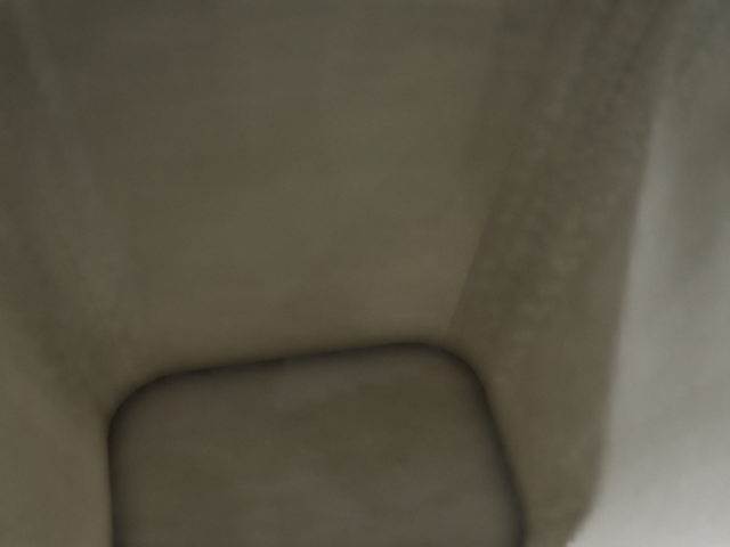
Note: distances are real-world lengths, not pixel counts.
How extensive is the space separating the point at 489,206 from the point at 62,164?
0.118 metres

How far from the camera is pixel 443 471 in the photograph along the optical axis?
0.316 m

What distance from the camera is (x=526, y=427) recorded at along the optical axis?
298mm

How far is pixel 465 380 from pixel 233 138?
138 millimetres

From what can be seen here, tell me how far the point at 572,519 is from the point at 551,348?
1.88 inches

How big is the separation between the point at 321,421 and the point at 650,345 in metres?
0.139

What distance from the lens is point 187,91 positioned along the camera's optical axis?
224 millimetres

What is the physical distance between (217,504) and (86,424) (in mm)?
49

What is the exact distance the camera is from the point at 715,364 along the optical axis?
19.2 cm

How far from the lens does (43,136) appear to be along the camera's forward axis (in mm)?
224

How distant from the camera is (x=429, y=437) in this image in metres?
0.323

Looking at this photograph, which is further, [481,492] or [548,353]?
[481,492]

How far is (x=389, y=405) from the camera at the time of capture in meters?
0.329

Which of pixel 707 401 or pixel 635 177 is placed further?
pixel 635 177

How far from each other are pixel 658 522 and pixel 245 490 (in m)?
0.149

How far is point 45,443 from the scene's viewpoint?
0.806ft

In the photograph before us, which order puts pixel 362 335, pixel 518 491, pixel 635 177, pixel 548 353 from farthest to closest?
1. pixel 362 335
2. pixel 518 491
3. pixel 548 353
4. pixel 635 177

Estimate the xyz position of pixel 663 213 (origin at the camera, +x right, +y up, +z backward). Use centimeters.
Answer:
(6.5, 1.3, -20.7)

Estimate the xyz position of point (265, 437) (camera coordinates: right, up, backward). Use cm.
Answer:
(-3.4, -5.5, -32.2)

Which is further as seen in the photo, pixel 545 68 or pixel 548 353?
pixel 548 353

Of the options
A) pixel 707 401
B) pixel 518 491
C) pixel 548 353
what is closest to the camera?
pixel 707 401

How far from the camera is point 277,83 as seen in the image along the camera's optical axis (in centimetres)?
22.7

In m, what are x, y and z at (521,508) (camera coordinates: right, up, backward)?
(0.051, -0.076, -0.309)
